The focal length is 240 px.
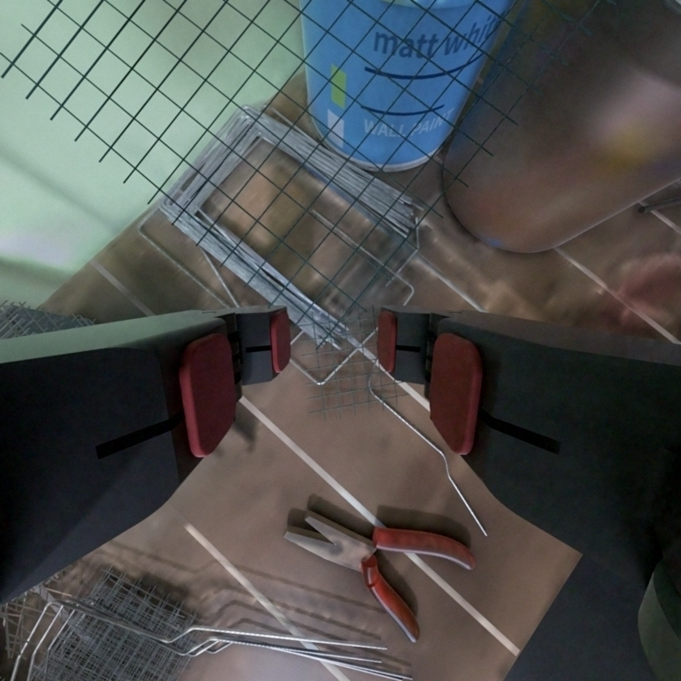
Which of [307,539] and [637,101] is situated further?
[307,539]

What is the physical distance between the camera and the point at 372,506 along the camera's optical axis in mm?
187

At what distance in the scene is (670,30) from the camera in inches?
3.63

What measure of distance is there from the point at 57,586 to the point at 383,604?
0.756ft

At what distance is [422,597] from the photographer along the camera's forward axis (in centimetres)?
18.0

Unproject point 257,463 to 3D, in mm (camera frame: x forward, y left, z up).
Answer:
(188, 64, -95)

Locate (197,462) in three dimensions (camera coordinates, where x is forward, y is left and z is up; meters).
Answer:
(0.069, 0.041, -0.035)

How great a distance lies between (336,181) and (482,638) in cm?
37.2

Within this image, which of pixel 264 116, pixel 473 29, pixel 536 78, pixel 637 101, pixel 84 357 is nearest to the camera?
pixel 84 357

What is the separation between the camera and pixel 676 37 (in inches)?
3.65

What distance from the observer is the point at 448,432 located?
7.6 centimetres

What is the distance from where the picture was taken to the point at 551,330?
6.6 centimetres

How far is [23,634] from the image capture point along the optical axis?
0.169 m

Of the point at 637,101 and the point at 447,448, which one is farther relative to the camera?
the point at 447,448

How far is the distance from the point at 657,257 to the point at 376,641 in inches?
15.61

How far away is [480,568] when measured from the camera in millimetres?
184

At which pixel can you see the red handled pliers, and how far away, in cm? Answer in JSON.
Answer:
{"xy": [340, 552], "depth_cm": 17.4}

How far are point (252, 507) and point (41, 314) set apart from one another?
19.4cm
